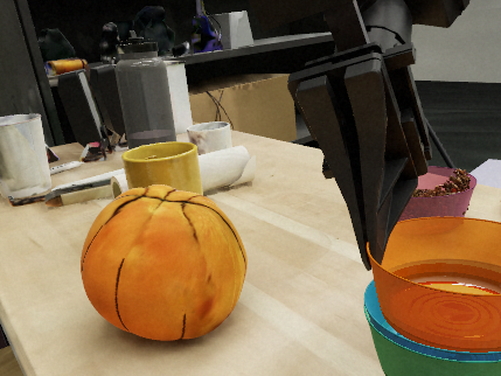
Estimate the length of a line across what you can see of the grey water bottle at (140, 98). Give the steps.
Physical span ≈ 9.0 cm
Edges: (120, 102), (170, 94)
Span in the image = √((170 − 120)² + (102 − 94)²) = 51 px
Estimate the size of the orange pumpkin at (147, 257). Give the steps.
Physical span ≈ 12.7 cm
Edges: (86, 237), (241, 289)
Span in the image = √((241 − 86)² + (289 − 237)²) = 163 px
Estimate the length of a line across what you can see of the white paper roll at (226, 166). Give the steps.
Physical span ≈ 5.2 cm
Edges: (224, 149), (230, 184)
Span in the image = √((230 − 224)² + (184 − 149)²) = 36 px
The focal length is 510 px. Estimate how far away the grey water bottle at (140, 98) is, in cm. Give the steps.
Distance from the camera = focal length × physical span / span in the image = 510 × 9.0 / 51 = 90.0 cm
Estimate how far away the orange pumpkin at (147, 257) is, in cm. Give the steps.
Distance from the camera = focal length × physical span / span in the image = 510 × 12.7 / 163 = 39.7 cm
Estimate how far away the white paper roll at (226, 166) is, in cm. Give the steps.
Distance from the camera = focal length × physical span / span in the image = 510 × 5.2 / 36 = 73.7 cm
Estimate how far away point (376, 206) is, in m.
0.324
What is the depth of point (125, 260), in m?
0.370
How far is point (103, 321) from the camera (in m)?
0.453
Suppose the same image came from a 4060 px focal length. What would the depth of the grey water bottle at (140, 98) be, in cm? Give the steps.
Distance from the camera = focal length × physical span / span in the image = 4060 × 9.0 / 51 = 716.5 cm
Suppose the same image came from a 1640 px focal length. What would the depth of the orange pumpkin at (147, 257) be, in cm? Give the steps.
Distance from the camera = focal length × physical span / span in the image = 1640 × 12.7 / 163 = 127.8 cm
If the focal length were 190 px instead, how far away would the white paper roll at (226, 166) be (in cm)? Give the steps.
Distance from the camera = focal length × physical span / span in the image = 190 × 5.2 / 36 = 27.4 cm
